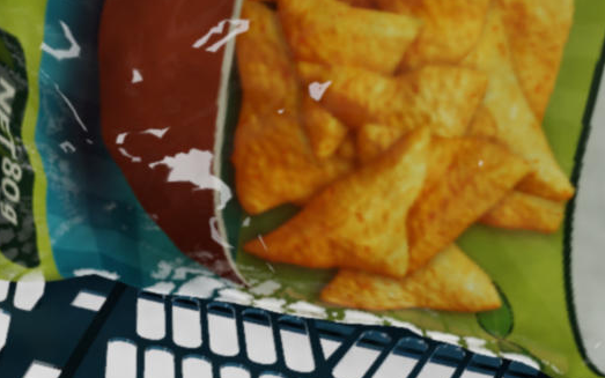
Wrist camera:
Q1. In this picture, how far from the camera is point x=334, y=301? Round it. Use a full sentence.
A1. Measured from the camera, point x=334, y=301 is 20 cm away.

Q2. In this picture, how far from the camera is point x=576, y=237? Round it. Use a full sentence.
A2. Measured from the camera, point x=576, y=237 is 17 cm away.

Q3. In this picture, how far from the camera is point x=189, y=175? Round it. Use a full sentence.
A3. Measured from the camera, point x=189, y=175 is 18 cm away.

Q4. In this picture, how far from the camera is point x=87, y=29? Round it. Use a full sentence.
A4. Measured from the camera, point x=87, y=29 is 18 cm away.

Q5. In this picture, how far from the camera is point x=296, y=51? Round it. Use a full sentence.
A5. Measured from the camera, point x=296, y=51 is 17 cm away.

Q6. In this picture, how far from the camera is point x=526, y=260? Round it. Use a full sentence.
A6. Measured from the camera, point x=526, y=260 is 18 cm away.

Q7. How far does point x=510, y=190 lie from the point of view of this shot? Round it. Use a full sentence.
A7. From where the picture was taken, point x=510, y=190 is about 17 cm away.

